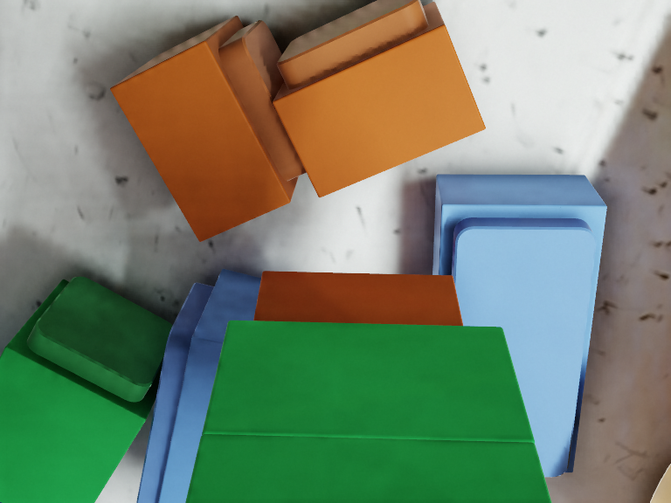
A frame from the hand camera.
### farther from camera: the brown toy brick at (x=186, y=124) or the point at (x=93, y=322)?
The point at (x=93, y=322)

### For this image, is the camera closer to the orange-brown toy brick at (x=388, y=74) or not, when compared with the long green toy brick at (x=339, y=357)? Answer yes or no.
No

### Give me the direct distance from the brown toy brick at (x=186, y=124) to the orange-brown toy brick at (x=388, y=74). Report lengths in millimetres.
~36 mm

